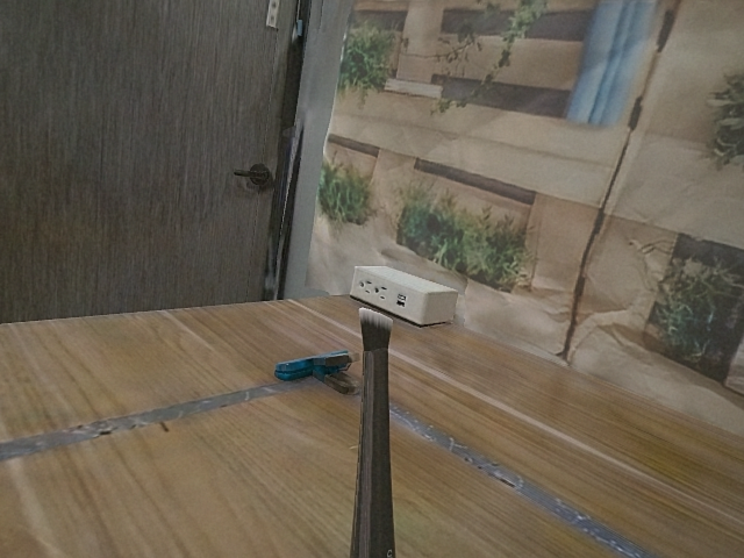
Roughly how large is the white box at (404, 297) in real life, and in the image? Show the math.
Physical size ≈ 15.4 cm
Opposite edges: (352, 279), (454, 314)
Apparent size = √((454 - 352)² + (314 - 279)²) = 108 px
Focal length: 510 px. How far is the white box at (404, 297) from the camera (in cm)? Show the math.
Depth = focal length × physical size / apparent size = 510 × 15.4 / 108 = 72.7 cm
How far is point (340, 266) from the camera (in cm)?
90.4
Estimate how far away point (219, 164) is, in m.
1.929
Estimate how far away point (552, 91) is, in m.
0.572
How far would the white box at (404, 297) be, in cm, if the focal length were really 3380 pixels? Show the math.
Depth = focal length × physical size / apparent size = 3380 × 15.4 / 108 = 482.0 cm
